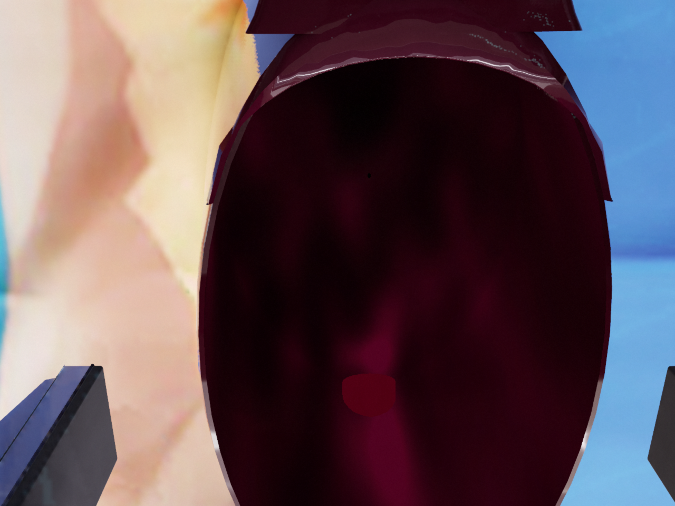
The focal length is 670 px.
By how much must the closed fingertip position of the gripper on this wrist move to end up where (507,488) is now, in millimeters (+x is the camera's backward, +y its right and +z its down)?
(-19, 32, 36)

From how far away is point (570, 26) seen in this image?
0.305ft

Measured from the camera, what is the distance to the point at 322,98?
23.2 centimetres

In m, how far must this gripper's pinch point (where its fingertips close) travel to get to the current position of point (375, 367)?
0.142

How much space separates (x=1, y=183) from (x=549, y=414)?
0.210 meters

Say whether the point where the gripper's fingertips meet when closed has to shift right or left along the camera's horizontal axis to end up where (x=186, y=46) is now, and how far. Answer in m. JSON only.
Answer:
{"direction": "left", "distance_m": 0.060}

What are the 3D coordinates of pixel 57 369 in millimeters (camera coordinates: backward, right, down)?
(-281, -118, 49)

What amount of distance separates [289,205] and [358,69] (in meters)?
0.055

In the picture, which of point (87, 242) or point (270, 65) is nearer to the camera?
point (270, 65)

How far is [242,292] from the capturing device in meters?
0.242

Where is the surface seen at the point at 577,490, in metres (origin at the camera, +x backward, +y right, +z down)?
(-0.305, 0.110, 0.109)

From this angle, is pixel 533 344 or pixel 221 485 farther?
pixel 221 485

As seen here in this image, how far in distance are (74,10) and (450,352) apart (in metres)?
0.184

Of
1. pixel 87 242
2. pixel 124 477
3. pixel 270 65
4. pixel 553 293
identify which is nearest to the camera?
pixel 270 65

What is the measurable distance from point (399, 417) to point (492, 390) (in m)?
0.051

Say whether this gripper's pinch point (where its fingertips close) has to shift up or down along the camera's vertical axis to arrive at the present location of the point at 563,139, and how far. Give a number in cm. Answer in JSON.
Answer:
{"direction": "up", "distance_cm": 4.1}

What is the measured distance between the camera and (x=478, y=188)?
0.244 m

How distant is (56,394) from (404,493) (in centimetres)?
11.7

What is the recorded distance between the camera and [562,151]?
13.9 centimetres

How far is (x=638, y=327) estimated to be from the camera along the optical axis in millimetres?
272

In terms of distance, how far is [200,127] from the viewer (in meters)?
0.240

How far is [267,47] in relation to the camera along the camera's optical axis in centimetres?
10.8

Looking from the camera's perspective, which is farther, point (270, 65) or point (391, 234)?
point (391, 234)

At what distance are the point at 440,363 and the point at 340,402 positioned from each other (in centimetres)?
4.2

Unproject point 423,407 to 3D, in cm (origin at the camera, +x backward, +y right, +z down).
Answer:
(-23.8, 3.1, 5.5)

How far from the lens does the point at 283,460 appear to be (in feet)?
0.585

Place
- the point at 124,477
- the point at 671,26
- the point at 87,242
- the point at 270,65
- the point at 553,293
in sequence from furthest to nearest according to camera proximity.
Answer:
the point at 124,477
the point at 87,242
the point at 671,26
the point at 553,293
the point at 270,65
